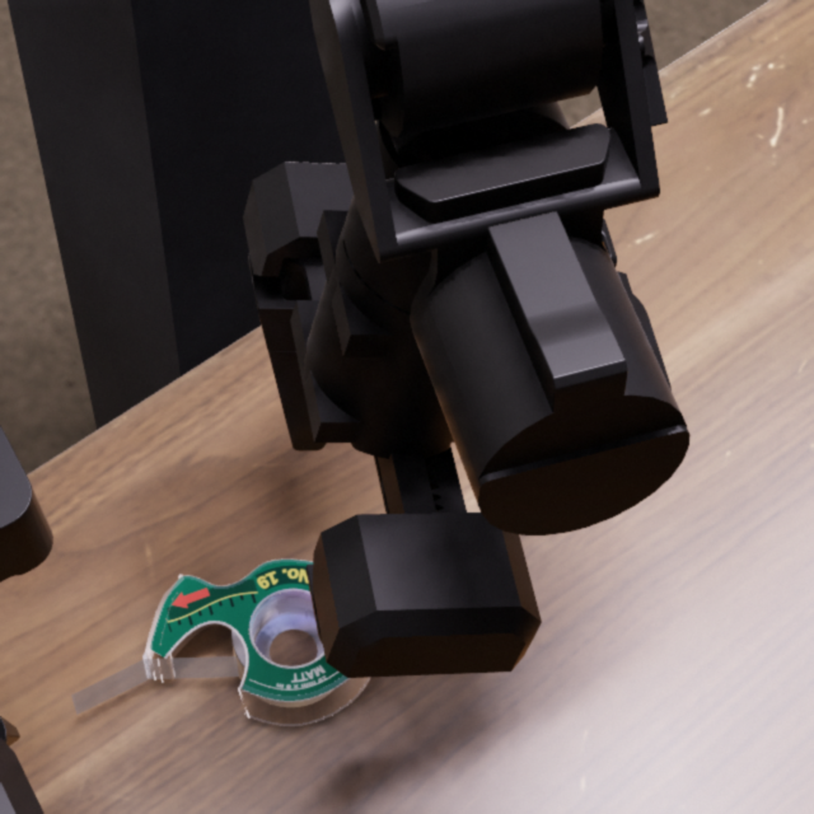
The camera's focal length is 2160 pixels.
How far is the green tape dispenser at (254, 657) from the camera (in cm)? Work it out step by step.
Actual size ~ 5.3 cm
Opposite edges: (242, 578), (265, 723)
Apparent size = sqrt((265 - 242)**2 + (723 - 578)**2) = 147 px
Distance = focal length * actual size / apparent size = 2160 * 5.3 / 147 = 77.9 cm
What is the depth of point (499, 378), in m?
0.540
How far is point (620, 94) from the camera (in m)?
0.555
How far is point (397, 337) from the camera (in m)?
0.617
